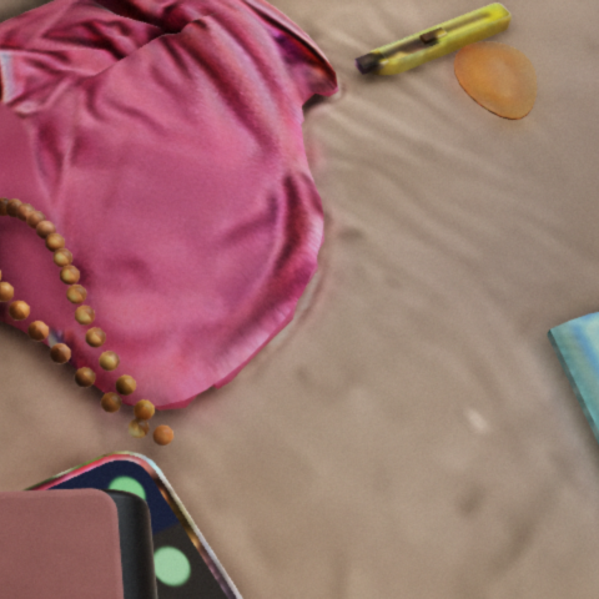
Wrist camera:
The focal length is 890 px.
distance from camera to the yellow utility knife near (x=487, y=16), in millimeters? Answer: Approx. 493 mm
Estimate the yellow utility knife near (x=487, y=16)'s real width, not how big it looks in the image. [millimeters] Answer: Approx. 17 mm
